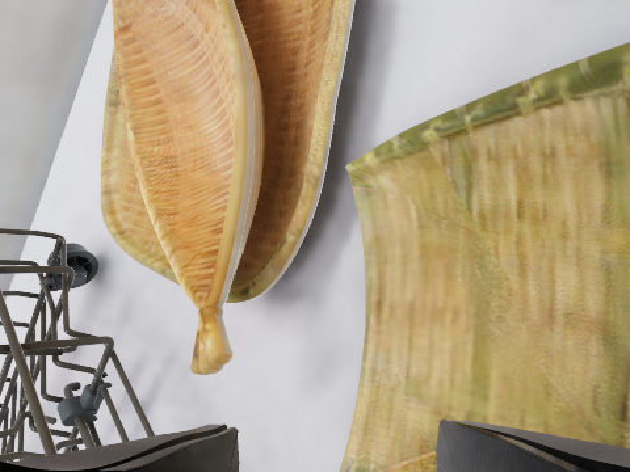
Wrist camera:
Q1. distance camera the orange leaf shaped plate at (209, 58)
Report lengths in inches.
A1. 12.2 in

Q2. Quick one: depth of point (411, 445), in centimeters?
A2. 19.9 cm

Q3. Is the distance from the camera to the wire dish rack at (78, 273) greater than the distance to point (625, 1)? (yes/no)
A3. yes

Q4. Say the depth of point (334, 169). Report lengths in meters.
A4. 0.263 m

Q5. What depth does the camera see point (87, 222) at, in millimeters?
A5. 453 mm

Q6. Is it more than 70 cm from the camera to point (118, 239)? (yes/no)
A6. no

